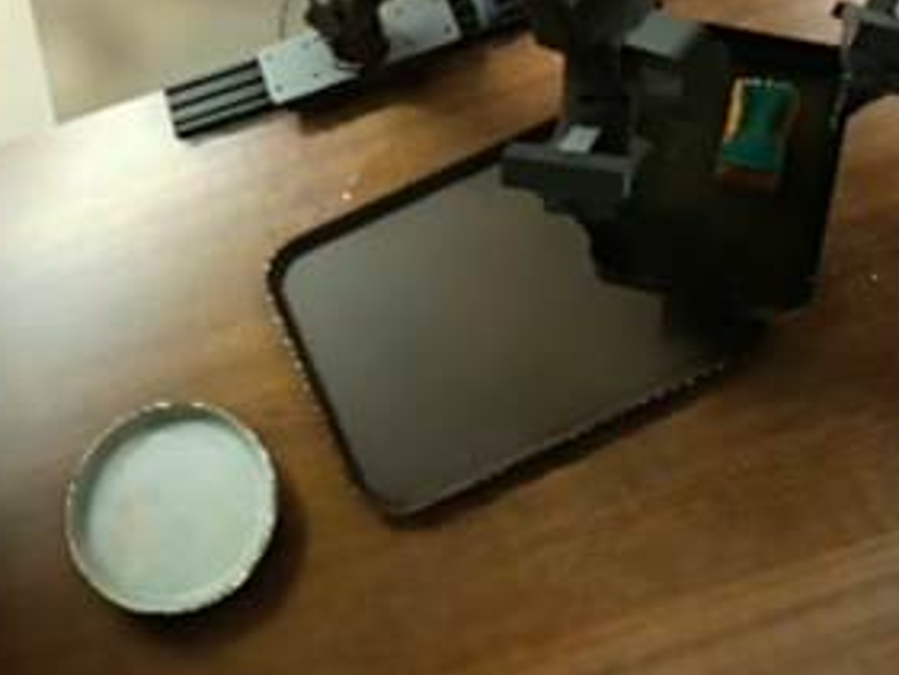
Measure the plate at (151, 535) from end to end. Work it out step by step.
True size ≈ 18.4 cm
Edges: (169, 403), (169, 611)
Size in the image = 611 - 403 = 208 px
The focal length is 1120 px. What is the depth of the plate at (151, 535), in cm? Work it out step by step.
Depth = focal length · true size / size in the image = 1120 · 18.4 / 208 = 99.1 cm
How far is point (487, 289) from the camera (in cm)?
105.2
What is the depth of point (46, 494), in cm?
103.7
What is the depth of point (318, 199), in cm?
111.6
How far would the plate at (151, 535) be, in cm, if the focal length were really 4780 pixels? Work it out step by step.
Depth = focal length · true size / size in the image = 4780 · 18.4 / 208 = 422.8 cm
